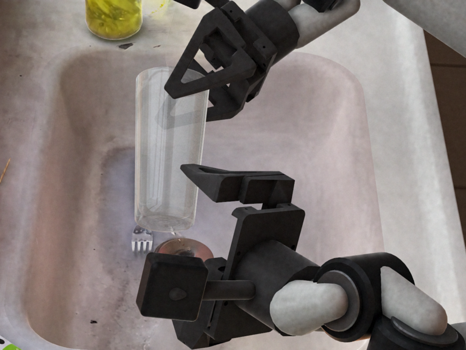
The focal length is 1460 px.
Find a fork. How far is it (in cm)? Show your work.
Position in the image: (145, 234)
Edge pixels: (131, 239), (152, 239)
Span in the image = 152 - 131 = 21 px
Real span ~ 2.1 cm
Depth = focal length * real span / span in the image = 1460 * 2.1 / 21 = 146.0 cm
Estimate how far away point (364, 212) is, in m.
1.396
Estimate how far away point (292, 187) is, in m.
1.093
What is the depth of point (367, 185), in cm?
142.3
